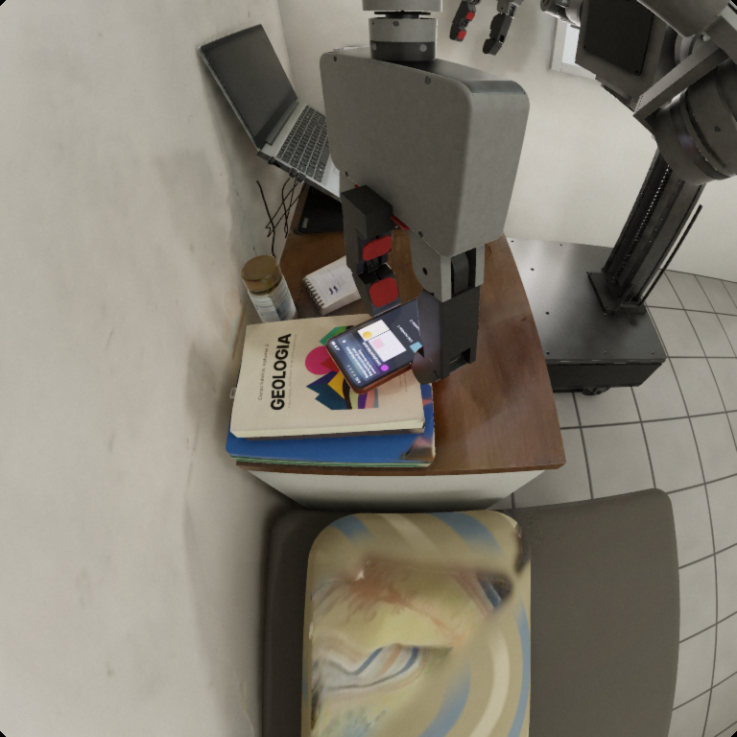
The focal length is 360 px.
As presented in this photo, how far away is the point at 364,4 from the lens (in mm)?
129

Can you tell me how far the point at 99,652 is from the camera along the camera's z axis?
18.4 centimetres

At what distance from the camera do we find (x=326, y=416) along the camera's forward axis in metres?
0.40

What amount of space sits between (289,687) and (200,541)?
325mm

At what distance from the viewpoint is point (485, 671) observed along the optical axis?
13.23 inches

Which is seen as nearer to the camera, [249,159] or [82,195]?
[82,195]

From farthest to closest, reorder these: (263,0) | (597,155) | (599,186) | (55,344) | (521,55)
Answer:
(599,186), (597,155), (521,55), (263,0), (55,344)

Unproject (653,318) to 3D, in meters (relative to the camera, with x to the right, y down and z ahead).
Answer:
(1.452, -0.257, 1.400)

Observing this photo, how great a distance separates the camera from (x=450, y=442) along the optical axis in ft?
1.45

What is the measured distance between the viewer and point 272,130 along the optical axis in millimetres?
604

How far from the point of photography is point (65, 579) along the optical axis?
182 mm

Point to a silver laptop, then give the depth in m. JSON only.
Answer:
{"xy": [302, 134], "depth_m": 0.677}

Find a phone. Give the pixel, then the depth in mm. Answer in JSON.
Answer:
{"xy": [385, 349], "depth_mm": 390}

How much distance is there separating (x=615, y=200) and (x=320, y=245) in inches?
59.77

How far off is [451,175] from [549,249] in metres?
1.16

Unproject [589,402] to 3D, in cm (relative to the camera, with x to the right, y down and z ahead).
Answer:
(87.7, 13.5, 122.2)

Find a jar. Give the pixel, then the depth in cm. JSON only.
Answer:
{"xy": [273, 302], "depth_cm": 49.2}

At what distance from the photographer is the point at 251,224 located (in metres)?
0.70

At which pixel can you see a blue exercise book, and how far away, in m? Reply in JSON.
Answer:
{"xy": [359, 452], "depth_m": 0.419}

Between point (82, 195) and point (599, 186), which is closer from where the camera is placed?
point (82, 195)

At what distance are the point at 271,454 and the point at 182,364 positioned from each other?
0.551ft
